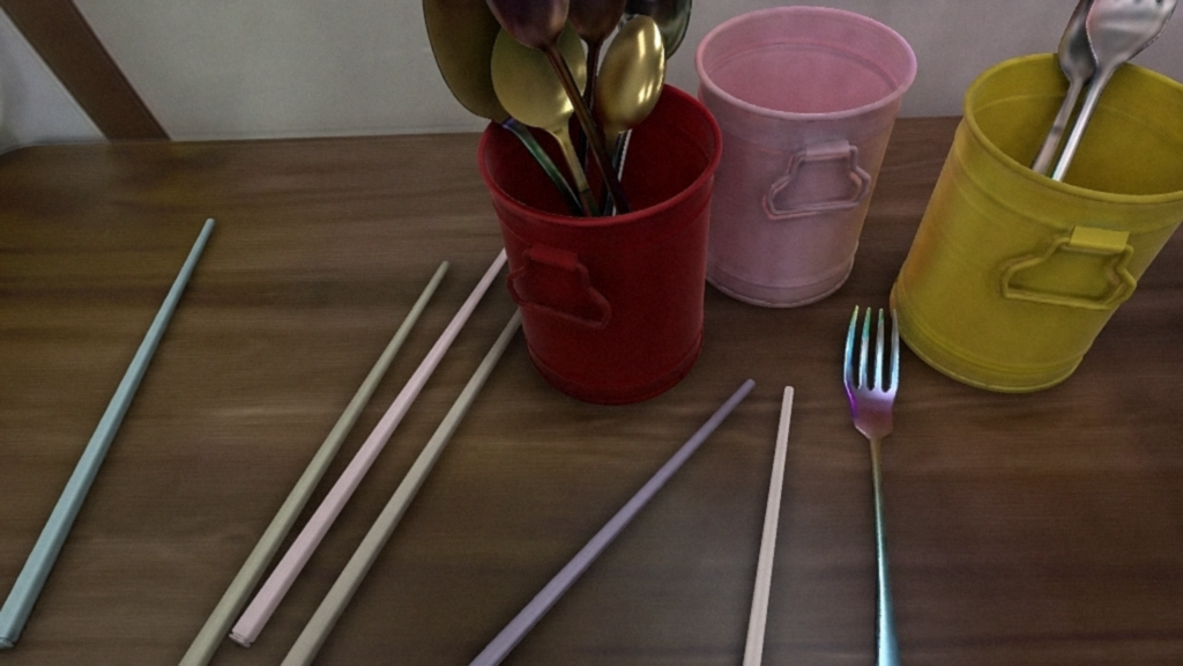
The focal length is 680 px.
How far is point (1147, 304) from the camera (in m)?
0.335
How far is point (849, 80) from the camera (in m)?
0.326
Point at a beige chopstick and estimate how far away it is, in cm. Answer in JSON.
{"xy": [376, 545], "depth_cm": 26.9}
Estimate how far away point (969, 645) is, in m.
0.243
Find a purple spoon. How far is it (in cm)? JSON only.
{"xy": [540, 34], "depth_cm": 25.0}
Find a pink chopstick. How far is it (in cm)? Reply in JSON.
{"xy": [347, 485], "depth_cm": 28.6}
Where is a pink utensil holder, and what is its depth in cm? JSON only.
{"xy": [823, 68], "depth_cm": 33.0}
